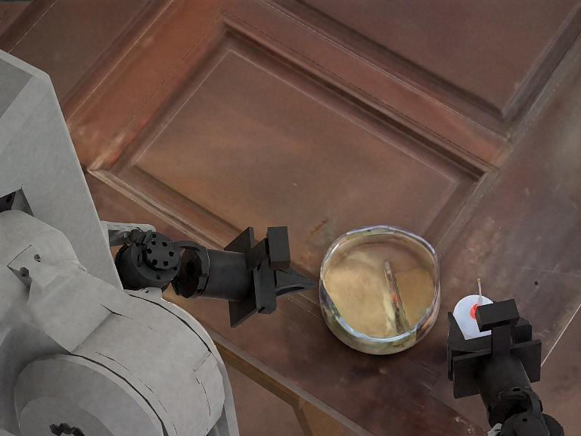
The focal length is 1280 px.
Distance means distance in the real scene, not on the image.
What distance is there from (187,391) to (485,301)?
752 mm

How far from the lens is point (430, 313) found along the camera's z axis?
1.557 meters

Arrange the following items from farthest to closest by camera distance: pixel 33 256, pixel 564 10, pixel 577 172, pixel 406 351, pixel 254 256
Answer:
pixel 564 10, pixel 577 172, pixel 406 351, pixel 254 256, pixel 33 256

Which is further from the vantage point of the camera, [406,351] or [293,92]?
[293,92]

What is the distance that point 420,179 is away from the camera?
170.7 centimetres

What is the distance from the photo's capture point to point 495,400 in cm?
139.8

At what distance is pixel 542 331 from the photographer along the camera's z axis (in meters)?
1.609

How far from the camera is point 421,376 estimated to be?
1586 mm

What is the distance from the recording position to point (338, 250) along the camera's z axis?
5.377ft

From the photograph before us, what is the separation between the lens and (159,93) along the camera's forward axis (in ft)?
5.792

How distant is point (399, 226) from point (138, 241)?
40.5 cm

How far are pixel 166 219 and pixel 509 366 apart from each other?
508 millimetres

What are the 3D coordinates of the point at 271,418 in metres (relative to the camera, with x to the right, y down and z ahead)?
(-0.035, 0.366, 2.327)

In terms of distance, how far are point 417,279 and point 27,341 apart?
0.877 metres

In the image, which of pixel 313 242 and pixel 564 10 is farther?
pixel 564 10

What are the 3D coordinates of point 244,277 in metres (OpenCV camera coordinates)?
(-0.053, 0.068, 1.472)

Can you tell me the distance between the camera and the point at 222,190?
1704mm
